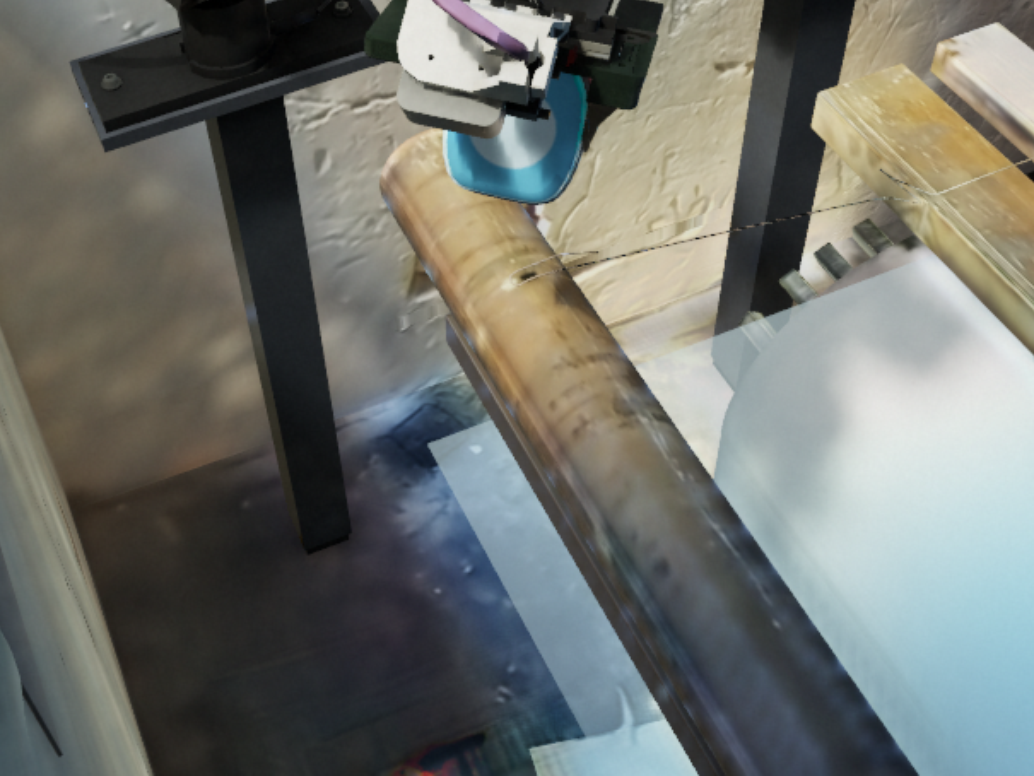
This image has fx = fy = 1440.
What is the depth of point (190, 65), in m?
1.017
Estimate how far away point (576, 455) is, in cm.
79.2
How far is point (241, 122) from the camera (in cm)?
106.0
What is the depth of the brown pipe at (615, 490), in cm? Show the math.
True size ≈ 7.5 cm
Opposite edges: (574, 519), (686, 441)
Size in pixels = √((686 - 574)² + (519 - 441)²) = 136 px
Depth = focal length × true size / size in pixels = 1440 × 7.5 / 136 = 79.4 cm
